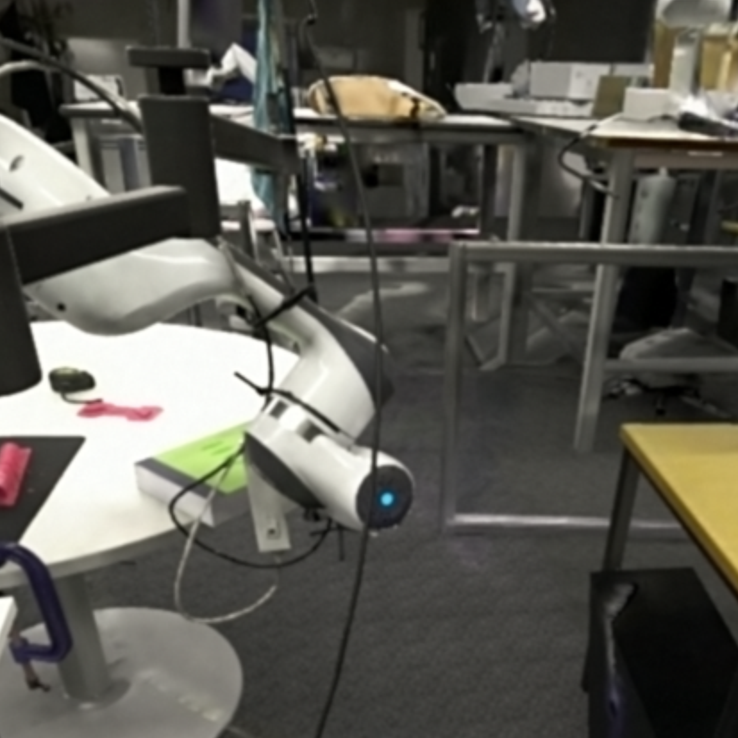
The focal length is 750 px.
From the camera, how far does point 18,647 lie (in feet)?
3.206

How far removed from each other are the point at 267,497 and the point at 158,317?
267 millimetres

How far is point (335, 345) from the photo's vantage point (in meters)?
0.770

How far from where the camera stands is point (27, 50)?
64.8cm

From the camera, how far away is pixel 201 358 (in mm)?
1763

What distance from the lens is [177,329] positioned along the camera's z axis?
1.978m

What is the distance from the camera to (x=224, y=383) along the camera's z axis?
1607 mm

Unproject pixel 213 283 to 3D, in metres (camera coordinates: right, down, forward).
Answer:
(-0.145, -0.059, 0.718)

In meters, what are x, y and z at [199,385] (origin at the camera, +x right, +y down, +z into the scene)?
(-0.363, 0.063, 1.595)

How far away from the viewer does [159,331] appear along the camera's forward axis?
1960 mm

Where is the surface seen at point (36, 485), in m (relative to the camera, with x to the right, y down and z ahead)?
(-0.515, 0.194, 1.155)

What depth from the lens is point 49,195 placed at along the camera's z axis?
2.125ft

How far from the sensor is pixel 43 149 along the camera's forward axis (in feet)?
2.189
